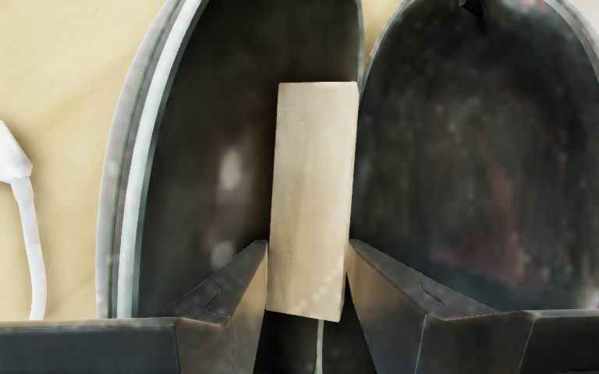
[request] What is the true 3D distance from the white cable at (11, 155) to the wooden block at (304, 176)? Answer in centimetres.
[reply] approx 8.8cm
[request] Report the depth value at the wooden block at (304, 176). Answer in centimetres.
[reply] Looks like 9.6cm.
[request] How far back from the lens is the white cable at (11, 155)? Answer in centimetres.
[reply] Approximately 9.2cm.
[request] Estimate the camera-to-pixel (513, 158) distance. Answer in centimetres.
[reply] About 9.9cm.
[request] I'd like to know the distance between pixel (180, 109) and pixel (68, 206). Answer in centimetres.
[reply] Approximately 5.7cm.
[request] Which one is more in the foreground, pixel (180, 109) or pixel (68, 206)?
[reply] Pixel (180, 109), by the look of it.
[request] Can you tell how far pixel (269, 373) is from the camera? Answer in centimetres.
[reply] Approximately 11.4cm.
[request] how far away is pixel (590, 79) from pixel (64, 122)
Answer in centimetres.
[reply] Roughly 15.3cm.
